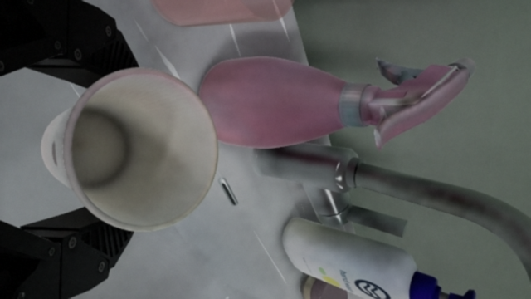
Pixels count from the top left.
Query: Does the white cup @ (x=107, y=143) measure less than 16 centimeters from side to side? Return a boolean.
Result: True
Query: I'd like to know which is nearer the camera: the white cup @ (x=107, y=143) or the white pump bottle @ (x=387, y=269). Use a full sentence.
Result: For the white cup @ (x=107, y=143) versus the white pump bottle @ (x=387, y=269), closer to the camera is the white cup.
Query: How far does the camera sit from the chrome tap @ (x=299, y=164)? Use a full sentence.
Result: Looking through the camera, the chrome tap @ (x=299, y=164) is about 31.5 centimeters away.
